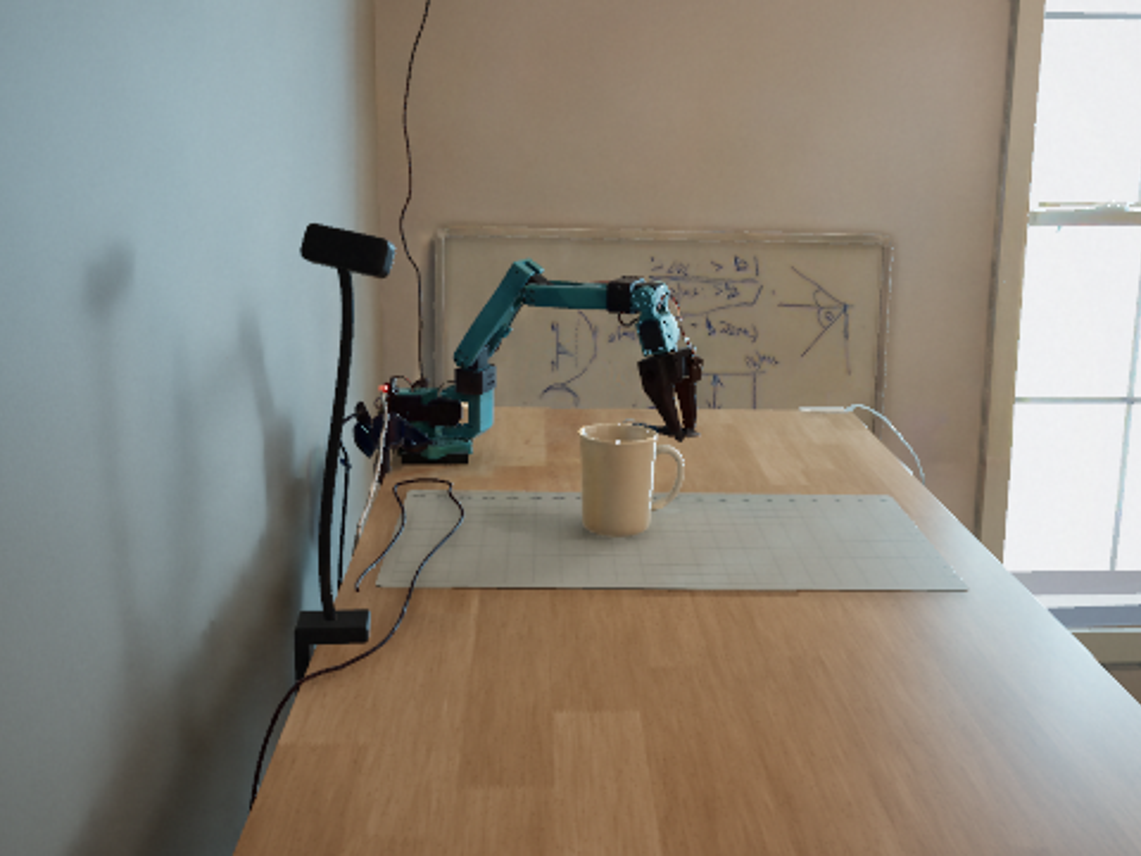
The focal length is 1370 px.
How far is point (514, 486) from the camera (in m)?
1.541
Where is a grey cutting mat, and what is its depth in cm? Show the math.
Pixel: (875, 562)
Endpoints: (399, 539), (931, 542)
Span in the image = sqrt((931 - 399)^2 + (542 - 539)^2) = 532 px
True span: about 52.6 cm
Depth = focal length * true span / span in the image = 1370 * 52.6 / 532 = 135.5 cm
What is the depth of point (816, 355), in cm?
263.4
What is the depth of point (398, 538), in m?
1.338
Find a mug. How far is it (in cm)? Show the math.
Pixel: (607, 471)
Endpoints: (630, 423), (634, 534)
Span in the image = sqrt((634 - 630)^2 + (534 - 423)^2) = 111 px
True span: about 11.8 cm
Depth = focal length * true span / span in the image = 1370 * 11.8 / 111 = 145.6 cm
